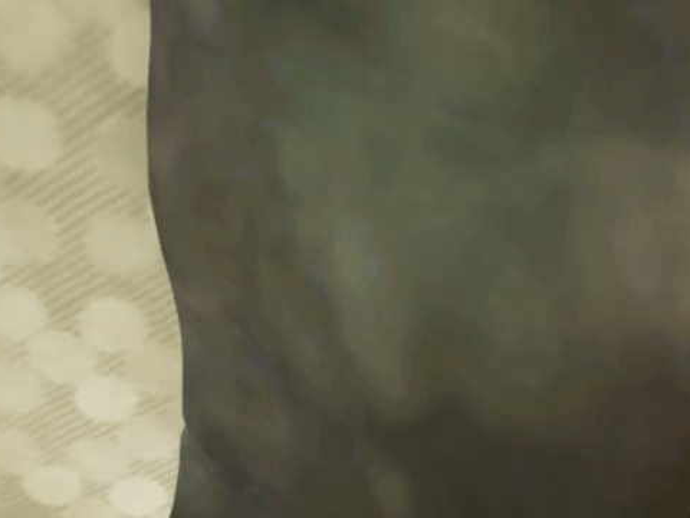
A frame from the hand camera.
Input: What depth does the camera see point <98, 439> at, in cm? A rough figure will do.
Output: 21
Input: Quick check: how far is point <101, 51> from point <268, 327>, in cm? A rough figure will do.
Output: 6
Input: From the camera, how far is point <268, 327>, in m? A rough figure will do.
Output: 0.12
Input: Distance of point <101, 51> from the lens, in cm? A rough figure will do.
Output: 15
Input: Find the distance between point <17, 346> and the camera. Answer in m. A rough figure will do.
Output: 0.19
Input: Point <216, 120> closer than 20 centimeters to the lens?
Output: yes
